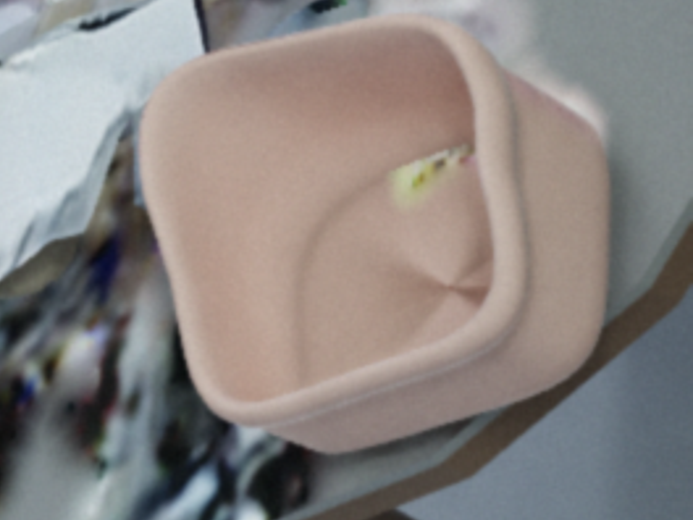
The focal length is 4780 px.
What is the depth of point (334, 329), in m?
2.712
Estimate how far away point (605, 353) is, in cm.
262.7
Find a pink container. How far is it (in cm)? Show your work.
Location: (316, 224)
Endpoints: (171, 278), (608, 169)
Span in pixels = sqrt((608 - 171)^2 + (278 - 169)^2) = 450 px
Real span ≈ 24.8 cm
Distance = focal length * real span / span in pixels = 4780 * 24.8 / 450 = 263.4 cm
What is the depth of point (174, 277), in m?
2.649
